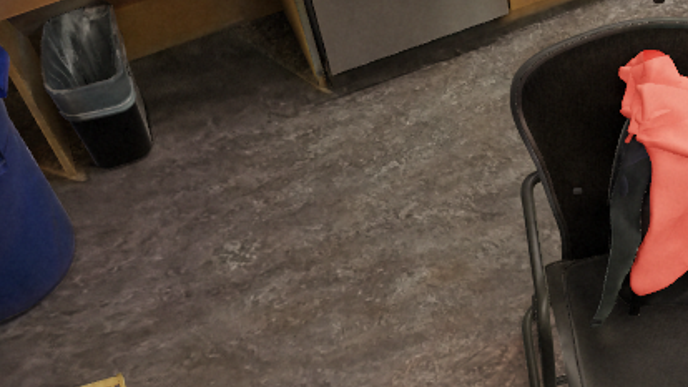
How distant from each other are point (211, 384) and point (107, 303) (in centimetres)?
44.4

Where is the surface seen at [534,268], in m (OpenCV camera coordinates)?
(0.385, 0.151, 2.303)

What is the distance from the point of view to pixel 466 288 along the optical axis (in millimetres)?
3116

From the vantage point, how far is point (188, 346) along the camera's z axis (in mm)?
3169

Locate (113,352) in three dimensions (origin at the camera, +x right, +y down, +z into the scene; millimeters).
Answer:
(-626, 433, 3202)

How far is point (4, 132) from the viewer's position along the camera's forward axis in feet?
9.87

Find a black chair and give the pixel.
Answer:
(622, 362)

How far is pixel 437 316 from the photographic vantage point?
3077mm

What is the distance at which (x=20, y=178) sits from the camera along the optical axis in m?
3.12

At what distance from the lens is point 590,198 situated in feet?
8.03

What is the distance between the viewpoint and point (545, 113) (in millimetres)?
2356

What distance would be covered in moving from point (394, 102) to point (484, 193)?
48.3cm

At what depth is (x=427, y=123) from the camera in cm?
352.2

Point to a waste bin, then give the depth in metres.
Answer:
(88, 93), 3.358 metres

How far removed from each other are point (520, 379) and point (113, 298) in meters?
1.19
